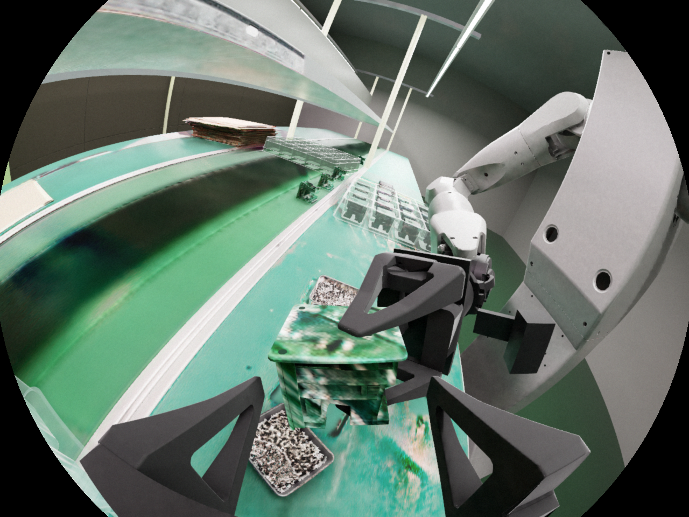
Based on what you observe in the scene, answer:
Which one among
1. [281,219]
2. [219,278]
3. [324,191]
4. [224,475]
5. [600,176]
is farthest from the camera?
[324,191]

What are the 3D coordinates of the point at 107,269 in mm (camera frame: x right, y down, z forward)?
(-424, 20, 284)

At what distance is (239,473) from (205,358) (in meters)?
0.236

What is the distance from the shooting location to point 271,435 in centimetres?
19.7

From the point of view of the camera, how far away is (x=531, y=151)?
39.2 cm

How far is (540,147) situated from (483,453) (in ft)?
2.910

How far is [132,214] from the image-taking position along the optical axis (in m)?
0.425

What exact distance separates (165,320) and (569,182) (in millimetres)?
648

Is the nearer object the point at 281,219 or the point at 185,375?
the point at 185,375

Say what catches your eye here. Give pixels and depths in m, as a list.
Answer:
- green boxy component (311, 353): 0.095 m
- clear plastic tray (328, 160): 1.111 m

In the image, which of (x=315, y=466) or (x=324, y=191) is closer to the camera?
(x=315, y=466)

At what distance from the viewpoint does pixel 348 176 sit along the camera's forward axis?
1.268 m

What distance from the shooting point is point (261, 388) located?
10.1 cm

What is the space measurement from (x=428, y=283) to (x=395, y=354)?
5.3cm

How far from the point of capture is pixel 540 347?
0.119 meters

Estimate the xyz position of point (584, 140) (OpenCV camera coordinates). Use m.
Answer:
(0.378, -0.185, 0.210)

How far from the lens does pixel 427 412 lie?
0.937 feet

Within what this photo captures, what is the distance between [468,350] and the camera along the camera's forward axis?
47.7 centimetres
